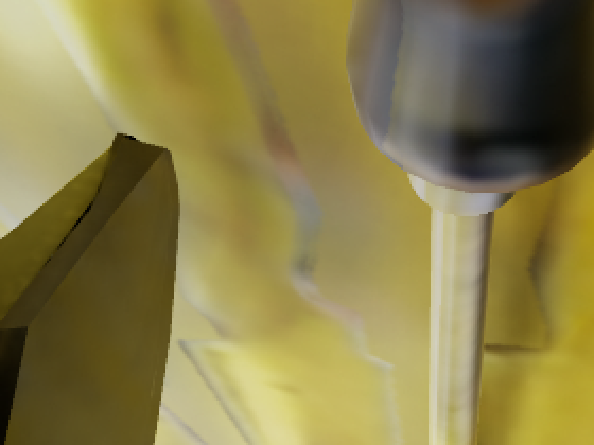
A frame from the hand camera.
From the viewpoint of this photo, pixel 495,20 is 14.1cm away.
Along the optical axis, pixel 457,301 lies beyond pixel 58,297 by 9.9cm.
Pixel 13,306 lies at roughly 10.6cm from the camera.
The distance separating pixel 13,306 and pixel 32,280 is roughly 0.6cm.
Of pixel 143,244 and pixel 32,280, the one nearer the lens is pixel 32,280.
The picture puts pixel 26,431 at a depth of 10.0cm.
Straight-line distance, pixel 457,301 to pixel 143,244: 7.6cm.
